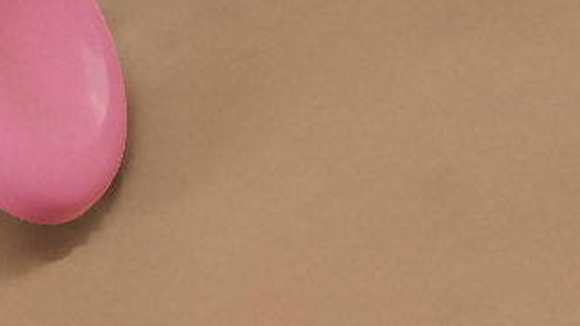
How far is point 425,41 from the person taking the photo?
85.8 centimetres

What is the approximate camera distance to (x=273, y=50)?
2.863 feet

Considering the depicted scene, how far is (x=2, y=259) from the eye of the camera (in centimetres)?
80.5

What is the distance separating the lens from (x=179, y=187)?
818 millimetres

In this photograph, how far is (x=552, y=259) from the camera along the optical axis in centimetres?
75.2

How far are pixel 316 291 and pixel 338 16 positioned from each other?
20.7 centimetres

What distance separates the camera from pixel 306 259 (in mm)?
775

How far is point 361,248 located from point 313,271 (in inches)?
1.21

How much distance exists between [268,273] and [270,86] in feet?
0.457

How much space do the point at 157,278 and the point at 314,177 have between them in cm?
11.2

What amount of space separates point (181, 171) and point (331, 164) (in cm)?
9.2

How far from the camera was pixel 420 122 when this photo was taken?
0.822m

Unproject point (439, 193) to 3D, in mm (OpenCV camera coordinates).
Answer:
(86, 18, 789)

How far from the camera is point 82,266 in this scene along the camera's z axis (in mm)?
794

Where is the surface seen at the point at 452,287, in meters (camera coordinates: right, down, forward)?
(0.089, 0.069, 0.750)

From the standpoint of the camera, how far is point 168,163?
0.831 metres

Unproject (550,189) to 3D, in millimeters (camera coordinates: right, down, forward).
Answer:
(148, 15, 780)
